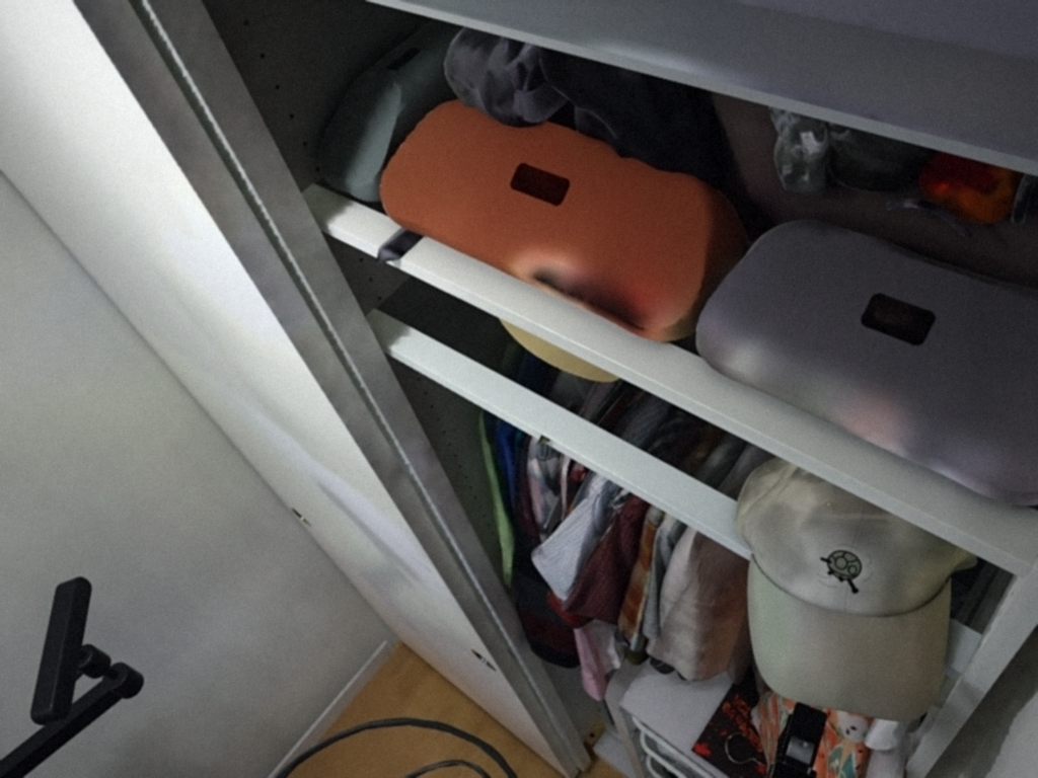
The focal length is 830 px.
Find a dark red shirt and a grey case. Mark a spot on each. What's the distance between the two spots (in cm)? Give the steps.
Dark red shirt: at (623, 538), depth ≈ 108.1 cm
Grey case: at (878, 316), depth ≈ 60.4 cm
Offset across the image ≈ 27.7 cm
Depth offset = 108.1 - 60.4 = 47.7 cm
Total distance = √(offset across the image² + depth offset²) = √(27.7² + 47.7²) = 55.2 cm
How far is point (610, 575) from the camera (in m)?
1.123
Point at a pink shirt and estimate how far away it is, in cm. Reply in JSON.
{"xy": [591, 667], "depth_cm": 150.5}
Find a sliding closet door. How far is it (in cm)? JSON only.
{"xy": [78, 98], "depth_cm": 72.4}
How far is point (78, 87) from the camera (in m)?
0.701
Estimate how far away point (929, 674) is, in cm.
61.7
